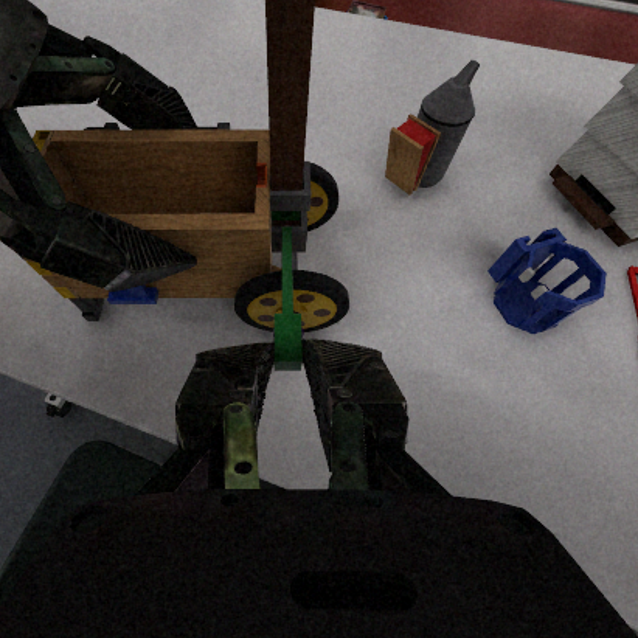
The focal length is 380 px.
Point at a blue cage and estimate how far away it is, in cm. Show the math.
Location: (511, 277)
Edge pixels: (518, 238), (567, 317)
Span in pixels = √((567 - 518)² + (317 - 238)²) = 93 px
Real span ≈ 6.6 cm
Distance = focal length · real span / span in pixels = 380 · 6.6 / 93 = 27.0 cm
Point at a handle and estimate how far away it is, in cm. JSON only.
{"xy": [287, 103], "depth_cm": 17.2}
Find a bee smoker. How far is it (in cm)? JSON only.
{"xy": [409, 148], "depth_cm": 31.2}
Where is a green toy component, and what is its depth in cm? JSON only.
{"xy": [284, 357], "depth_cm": 18.5}
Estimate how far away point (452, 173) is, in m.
0.39
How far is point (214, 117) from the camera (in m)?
0.43
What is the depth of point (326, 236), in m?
0.35
